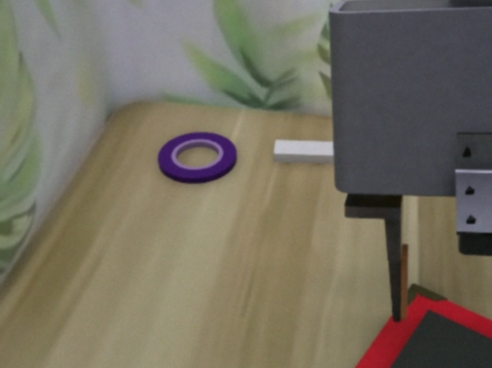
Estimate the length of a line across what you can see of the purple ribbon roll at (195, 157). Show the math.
Real size ≈ 7.1 cm
Edge pixels: (157, 157), (237, 157)
Size in the image = 237 − 157 = 80 px
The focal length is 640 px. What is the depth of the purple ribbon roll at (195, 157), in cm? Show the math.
Distance = focal length × real size ÷ size in the image = 640 × 7.1 ÷ 80 = 56.8 cm
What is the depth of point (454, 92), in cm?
27.0
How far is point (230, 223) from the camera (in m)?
0.512
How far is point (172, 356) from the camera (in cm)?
41.3
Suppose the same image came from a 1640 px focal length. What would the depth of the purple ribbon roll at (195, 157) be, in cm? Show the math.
Distance = focal length × real size ÷ size in the image = 1640 × 7.1 ÷ 80 = 145.6 cm
